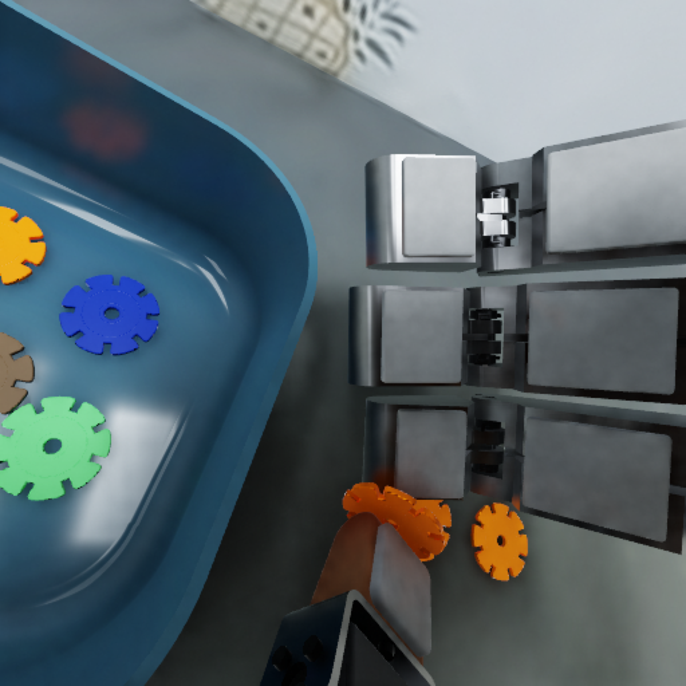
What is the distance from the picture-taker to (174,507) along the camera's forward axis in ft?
0.425

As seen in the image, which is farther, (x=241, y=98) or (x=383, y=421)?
(x=241, y=98)

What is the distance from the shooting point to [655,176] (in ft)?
0.301

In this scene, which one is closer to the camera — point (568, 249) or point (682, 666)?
point (568, 249)

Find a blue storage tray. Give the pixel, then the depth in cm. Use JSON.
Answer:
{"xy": [181, 402], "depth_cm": 14.6}

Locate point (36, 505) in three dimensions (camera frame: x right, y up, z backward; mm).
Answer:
(-94, -50, -120)

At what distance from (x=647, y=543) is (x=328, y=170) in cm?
20.7

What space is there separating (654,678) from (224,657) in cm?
21.3

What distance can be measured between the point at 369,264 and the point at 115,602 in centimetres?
12.4

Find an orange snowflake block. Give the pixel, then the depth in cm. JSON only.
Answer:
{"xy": [18, 233], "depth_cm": 14.0}

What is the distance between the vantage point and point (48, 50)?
0.111m

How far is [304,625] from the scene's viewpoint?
0.086m

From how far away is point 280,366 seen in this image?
0.101 m

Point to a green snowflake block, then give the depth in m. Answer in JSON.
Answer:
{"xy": [34, 470], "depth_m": 0.121}

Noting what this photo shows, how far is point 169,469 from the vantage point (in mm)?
137

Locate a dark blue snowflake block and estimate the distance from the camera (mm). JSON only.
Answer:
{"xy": [99, 336], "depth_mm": 140}

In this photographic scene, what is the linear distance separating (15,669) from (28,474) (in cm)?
4.9

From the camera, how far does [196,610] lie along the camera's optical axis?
129mm

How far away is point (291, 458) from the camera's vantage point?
0.158 metres

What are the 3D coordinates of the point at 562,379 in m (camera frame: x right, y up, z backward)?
(0.059, -0.010, -0.105)
